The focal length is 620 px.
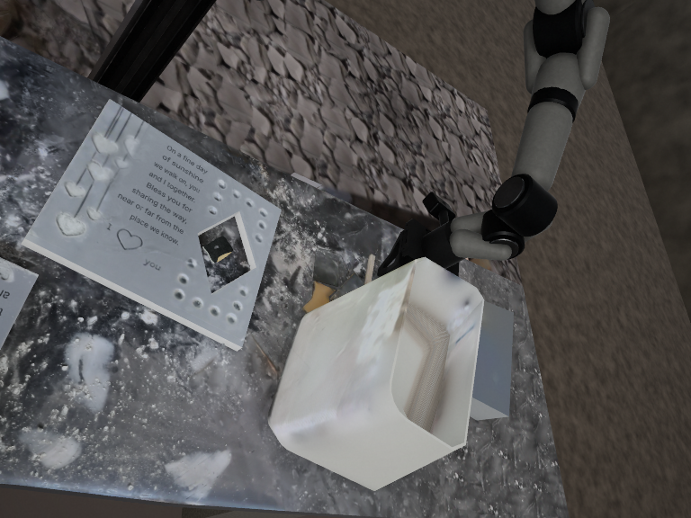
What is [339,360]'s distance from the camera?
0.728 m

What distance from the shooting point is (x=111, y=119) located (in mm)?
798

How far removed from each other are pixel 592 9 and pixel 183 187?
60.4 centimetres

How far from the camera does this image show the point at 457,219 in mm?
852

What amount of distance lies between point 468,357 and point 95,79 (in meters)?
0.988

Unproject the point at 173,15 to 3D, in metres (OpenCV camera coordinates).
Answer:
(-0.316, -0.447, 1.133)

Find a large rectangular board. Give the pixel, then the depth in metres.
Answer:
(147, 186), 0.792 metres

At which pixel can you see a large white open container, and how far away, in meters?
(345, 374), 0.699 meters

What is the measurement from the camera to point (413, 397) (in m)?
0.753

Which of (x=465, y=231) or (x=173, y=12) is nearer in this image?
(x=465, y=231)

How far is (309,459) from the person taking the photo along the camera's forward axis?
769 millimetres

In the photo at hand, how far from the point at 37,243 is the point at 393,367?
40.6 cm

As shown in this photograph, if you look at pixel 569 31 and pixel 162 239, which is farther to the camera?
pixel 569 31

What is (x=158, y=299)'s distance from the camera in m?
0.737

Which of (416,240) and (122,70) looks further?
(122,70)

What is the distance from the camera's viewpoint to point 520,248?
818 millimetres

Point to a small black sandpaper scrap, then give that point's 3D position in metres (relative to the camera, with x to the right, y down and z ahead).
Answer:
[222,246], at (-0.168, -0.017, 0.845)

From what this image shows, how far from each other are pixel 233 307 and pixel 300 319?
0.109 metres

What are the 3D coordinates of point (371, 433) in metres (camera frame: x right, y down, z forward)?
(0.027, 0.185, 0.656)

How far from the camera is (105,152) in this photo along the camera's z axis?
0.772 meters
